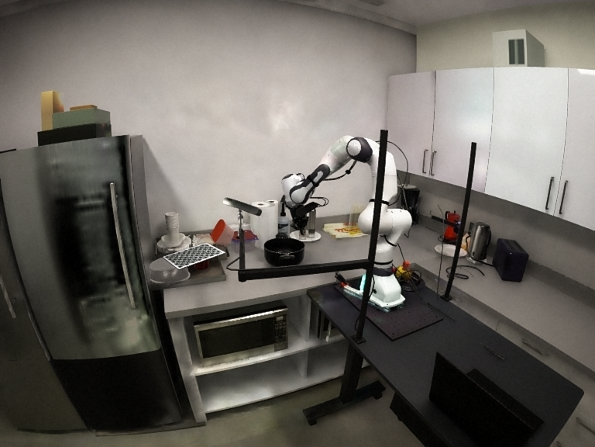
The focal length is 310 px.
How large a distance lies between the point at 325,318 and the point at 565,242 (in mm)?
1582

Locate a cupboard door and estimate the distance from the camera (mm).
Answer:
(532, 119), 1236 mm

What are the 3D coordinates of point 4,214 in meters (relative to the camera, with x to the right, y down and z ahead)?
(-1.277, -0.039, 0.904)

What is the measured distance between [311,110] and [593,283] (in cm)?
221.3

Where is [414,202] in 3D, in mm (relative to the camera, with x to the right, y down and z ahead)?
(981, -173, 2455)

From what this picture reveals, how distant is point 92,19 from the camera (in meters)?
1.311

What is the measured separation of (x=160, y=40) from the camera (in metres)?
1.551

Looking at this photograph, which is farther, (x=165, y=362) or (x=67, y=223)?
(x=165, y=362)

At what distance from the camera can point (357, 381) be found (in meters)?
1.661

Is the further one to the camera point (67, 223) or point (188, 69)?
point (188, 69)

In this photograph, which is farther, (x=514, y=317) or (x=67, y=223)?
(x=514, y=317)

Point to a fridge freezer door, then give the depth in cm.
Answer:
[98,382], 124.3 cm

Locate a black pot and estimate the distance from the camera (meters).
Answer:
(287, 247), 1.950 meters

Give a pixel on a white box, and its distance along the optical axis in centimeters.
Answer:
(511, 55), 125.5 centimeters

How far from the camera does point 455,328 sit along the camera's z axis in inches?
44.70

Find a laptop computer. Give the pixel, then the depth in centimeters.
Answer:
(512, 420), 46.2 centimeters

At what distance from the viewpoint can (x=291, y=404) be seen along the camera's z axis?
1807mm

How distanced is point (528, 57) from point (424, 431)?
1.864 meters

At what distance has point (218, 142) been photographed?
1914 millimetres

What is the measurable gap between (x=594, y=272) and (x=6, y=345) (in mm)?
3270

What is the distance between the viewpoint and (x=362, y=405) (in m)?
1.791

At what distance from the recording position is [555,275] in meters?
1.428
